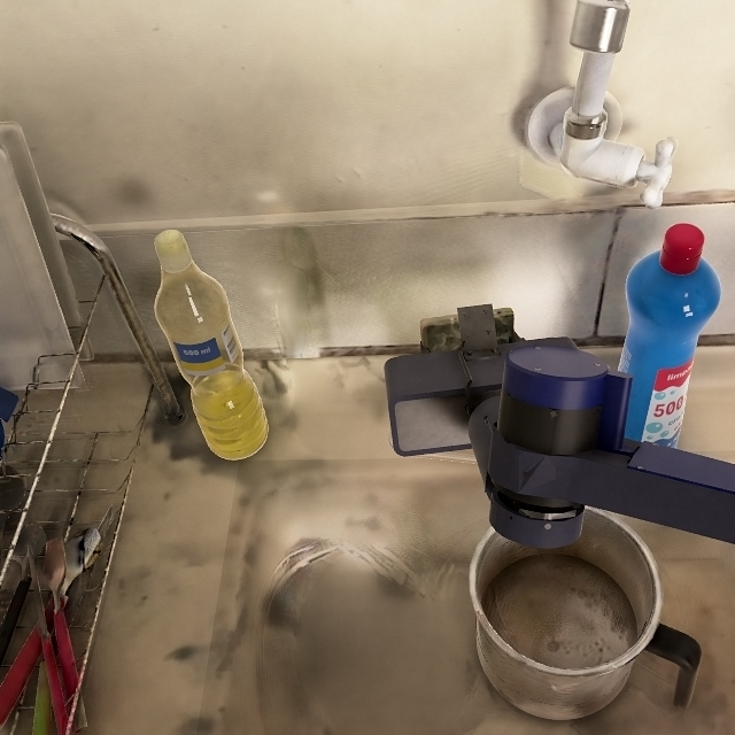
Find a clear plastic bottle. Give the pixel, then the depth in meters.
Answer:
(179,310), 0.682 meters

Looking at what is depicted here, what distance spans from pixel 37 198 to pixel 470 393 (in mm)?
347

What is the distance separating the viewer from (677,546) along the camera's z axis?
2.720ft

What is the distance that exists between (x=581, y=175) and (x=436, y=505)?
34.8 cm

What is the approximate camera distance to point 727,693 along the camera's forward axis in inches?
29.61

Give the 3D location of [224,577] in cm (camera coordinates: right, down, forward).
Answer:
(-12.4, 18.2, 75.5)

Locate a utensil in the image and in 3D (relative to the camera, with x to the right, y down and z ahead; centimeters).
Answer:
[45,706], at (-24.6, 25.9, 66.6)

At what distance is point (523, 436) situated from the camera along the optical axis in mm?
445

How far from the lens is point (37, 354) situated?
70.1 cm

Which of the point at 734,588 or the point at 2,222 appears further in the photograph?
the point at 734,588

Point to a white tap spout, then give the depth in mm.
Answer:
(604, 18), 382 mm

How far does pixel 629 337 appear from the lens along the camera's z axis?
698 millimetres

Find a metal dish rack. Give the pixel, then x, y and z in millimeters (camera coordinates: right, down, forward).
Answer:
(146, 346), at (-197, -19, 779)

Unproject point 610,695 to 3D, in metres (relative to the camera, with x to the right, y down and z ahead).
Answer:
(0.203, 0.274, 0.729)

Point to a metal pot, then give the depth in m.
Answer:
[555, 612], 0.765 m

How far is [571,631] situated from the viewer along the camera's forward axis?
0.753 metres

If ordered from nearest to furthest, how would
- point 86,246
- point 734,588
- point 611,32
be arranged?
point 611,32 → point 86,246 → point 734,588

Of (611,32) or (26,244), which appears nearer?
(611,32)

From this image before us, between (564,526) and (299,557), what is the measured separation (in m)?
0.445

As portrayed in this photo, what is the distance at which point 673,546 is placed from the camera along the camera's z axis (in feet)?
2.721

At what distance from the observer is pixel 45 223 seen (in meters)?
0.653

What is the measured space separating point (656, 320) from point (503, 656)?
28.8 centimetres
